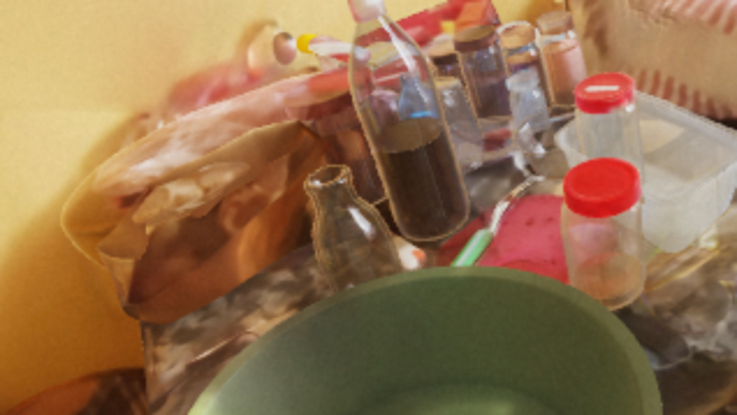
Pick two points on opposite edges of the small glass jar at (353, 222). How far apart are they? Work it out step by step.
Actual size ≈ 5.9 cm
Endpoints: (312, 236), (380, 214)
Size in pixels = √((380 − 312)² + (236 − 214)²) = 71 px
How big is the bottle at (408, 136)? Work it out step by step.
Actual size ≈ 22.0 cm
Endpoints: (370, 21), (442, 236)
Size in pixels = √((442 − 370)² + (236 − 21)²) = 227 px
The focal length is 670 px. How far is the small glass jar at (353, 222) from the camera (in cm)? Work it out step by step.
Distance from the camera = focal length × actual size / size in pixels = 670 × 5.9 / 71 = 55.7 cm
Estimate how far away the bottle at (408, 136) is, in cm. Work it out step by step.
Distance from the camera = focal length × actual size / size in pixels = 670 × 22.0 / 227 = 64.9 cm
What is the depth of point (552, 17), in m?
0.77
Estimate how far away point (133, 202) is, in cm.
69.4
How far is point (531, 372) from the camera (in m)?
0.43
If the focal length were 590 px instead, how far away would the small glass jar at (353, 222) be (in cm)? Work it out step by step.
Distance from the camera = focal length × actual size / size in pixels = 590 × 5.9 / 71 = 49.0 cm
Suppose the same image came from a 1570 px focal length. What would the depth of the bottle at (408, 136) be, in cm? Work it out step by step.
Distance from the camera = focal length × actual size / size in pixels = 1570 × 22.0 / 227 = 152.2 cm
